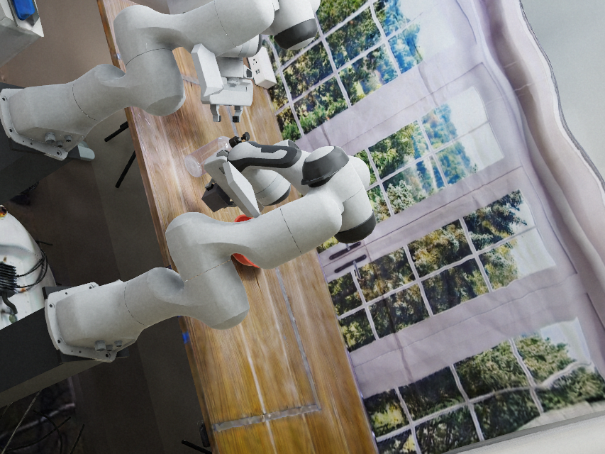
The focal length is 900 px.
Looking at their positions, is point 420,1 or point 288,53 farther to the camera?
point 288,53

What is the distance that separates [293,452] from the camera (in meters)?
2.441

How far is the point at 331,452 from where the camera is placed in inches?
101.70

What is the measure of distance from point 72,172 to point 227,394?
57.81 inches

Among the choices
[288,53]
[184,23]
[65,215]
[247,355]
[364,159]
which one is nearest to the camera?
[184,23]

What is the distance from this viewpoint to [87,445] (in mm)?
2991

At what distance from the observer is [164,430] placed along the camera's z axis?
10.847 ft

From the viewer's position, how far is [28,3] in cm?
299.9

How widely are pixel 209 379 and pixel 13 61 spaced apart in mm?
1752

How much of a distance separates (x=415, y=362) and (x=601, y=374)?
54.9 centimetres

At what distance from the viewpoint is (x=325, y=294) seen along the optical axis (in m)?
2.898

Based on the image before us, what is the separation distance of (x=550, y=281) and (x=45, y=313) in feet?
4.587

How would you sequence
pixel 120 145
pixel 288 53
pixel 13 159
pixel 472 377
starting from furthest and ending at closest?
pixel 120 145
pixel 288 53
pixel 472 377
pixel 13 159

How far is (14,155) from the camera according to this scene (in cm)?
213.2

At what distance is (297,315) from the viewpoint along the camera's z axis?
8.915 feet

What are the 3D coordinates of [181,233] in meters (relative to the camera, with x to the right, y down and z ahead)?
(-0.246, 0.012, 1.830)

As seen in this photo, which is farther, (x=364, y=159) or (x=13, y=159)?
(x=364, y=159)

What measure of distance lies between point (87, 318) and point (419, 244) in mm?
1190

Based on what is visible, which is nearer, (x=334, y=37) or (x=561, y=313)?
(x=561, y=313)

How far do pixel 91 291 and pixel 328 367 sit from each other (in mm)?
1002

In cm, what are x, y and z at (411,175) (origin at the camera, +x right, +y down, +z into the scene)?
(33.7, -15.9, 278.5)

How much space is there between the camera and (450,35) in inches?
107.26

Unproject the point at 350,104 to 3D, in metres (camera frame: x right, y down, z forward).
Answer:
(0.156, -0.395, 2.917)
